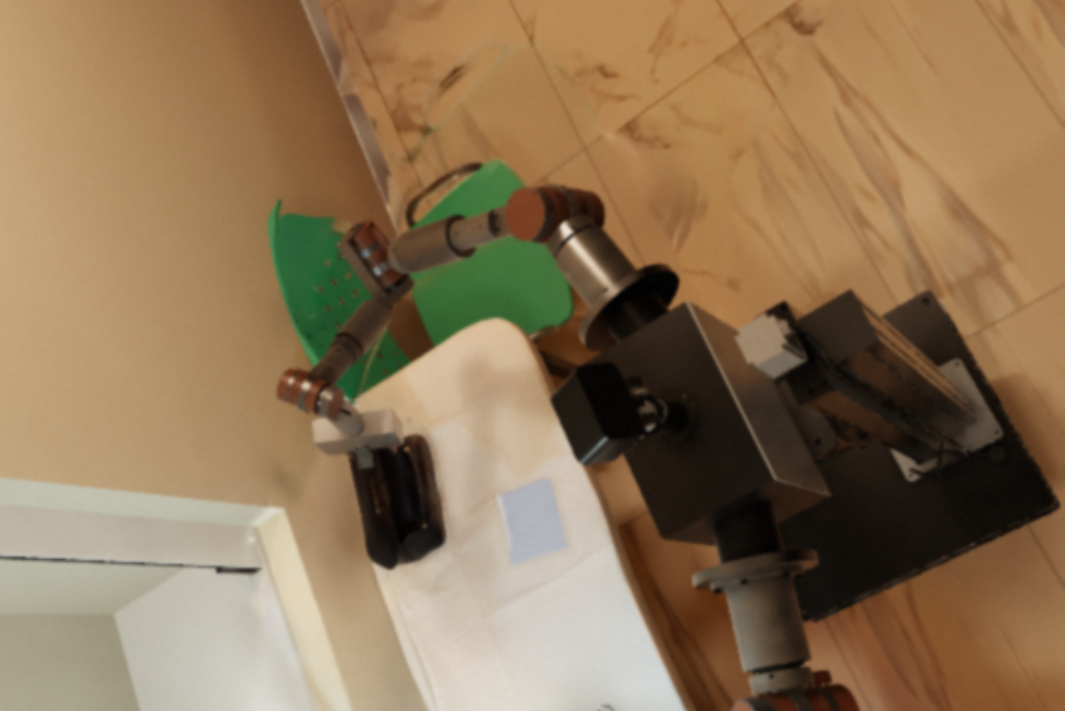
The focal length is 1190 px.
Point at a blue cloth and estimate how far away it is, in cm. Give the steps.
Position in the image: (531, 513)
Opposite edges: (522, 486), (539, 556)
Apparent span = sqrt((539 - 522)^2 + (556 - 486)^2) = 72 px
True span: about 13.8 cm
Distance = focal length * true span / apparent span = 1190 * 13.8 / 72 = 228.1 cm
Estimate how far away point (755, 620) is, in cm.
161.6
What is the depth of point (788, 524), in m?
2.385
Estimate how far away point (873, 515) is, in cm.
230.2
